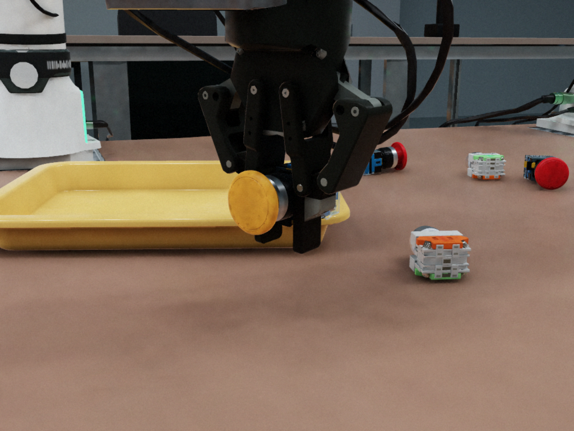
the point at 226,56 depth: 1642 mm
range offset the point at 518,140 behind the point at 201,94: 765 mm
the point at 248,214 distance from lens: 400 mm
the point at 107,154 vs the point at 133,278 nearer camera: The point at 133,278
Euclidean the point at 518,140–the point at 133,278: 897 mm
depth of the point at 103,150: 1071 mm
